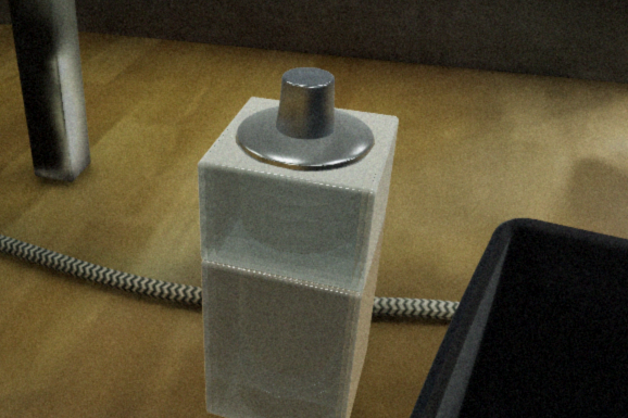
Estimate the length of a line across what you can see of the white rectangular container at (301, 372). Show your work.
Real span ≈ 4.4 cm
Edge pixels: (200, 240), (378, 265)
Span in pixels = sqrt((378 - 200)^2 + (265 - 240)^2) = 180 px
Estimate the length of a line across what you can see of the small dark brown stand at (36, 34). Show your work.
Real span ≈ 2.4 cm
Edge pixels: (13, 37), (78, 30)
Span in pixels = sqrt((78 - 13)^2 + (37 - 30)^2) = 65 px
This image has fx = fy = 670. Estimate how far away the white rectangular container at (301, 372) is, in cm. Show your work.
Distance = focal length * real span / span in pixels = 670 * 4.4 / 180 = 16.4 cm
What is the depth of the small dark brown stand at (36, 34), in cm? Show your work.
Distance = focal length * real span / span in pixels = 670 * 2.4 / 65 = 24.7 cm
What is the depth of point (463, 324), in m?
0.11
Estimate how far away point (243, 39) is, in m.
0.42
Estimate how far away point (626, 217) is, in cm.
26.1
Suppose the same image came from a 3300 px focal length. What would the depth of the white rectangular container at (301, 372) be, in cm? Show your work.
Distance = focal length * real span / span in pixels = 3300 * 4.4 / 180 = 80.7 cm
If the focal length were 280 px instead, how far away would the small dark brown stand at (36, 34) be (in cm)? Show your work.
Distance = focal length * real span / span in pixels = 280 * 2.4 / 65 = 10.3 cm
